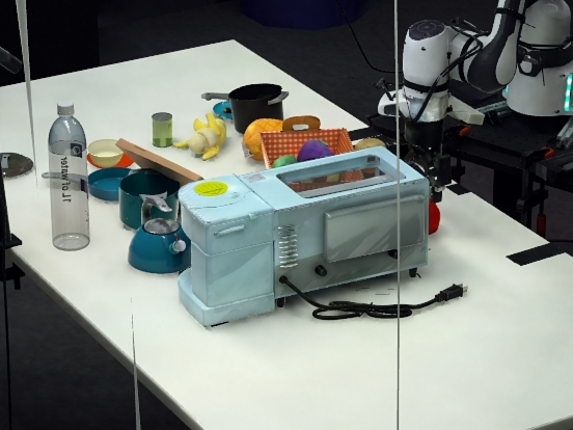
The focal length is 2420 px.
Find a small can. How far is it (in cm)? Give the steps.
Position in the image: (159, 129)
Opposite edges: (161, 112), (163, 147)
Size in pixels = √((163 − 161)² + (147 − 112)²) = 35 px
Real size ≈ 7.4 cm
Depth = focal length × real size ÷ size in pixels = 2420 × 7.4 ÷ 35 = 511.7 cm
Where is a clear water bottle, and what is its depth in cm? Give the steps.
Position in the image: (71, 179)
Opposite edges: (66, 115), (71, 251)
Size in pixels = √((71 − 66)² + (251 − 115)²) = 136 px
Real size ≈ 27.1 cm
Depth = focal length × real size ÷ size in pixels = 2420 × 27.1 ÷ 136 = 482.2 cm
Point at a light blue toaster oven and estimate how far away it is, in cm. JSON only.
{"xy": [294, 239], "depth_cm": 435.0}
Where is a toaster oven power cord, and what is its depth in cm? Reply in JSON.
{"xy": [340, 306], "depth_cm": 436.9}
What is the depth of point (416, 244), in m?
4.48
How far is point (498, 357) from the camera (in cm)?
424.0
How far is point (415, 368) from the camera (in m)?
4.21
